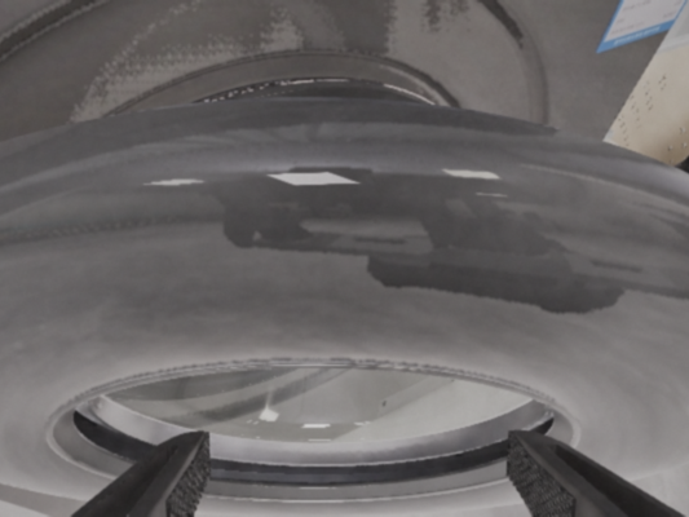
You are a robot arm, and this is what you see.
range delta point 497,106 minus point 114,491: 10 inches
range delta point 219,321 minus point 331,169: 1 inch
farthest of point 561,191 and point 189,496: point 561,191
estimated depth of point 375,292: 5 inches
distance point 189,496 to point 331,169: 3 inches
line length point 497,106 to point 375,292: 10 inches
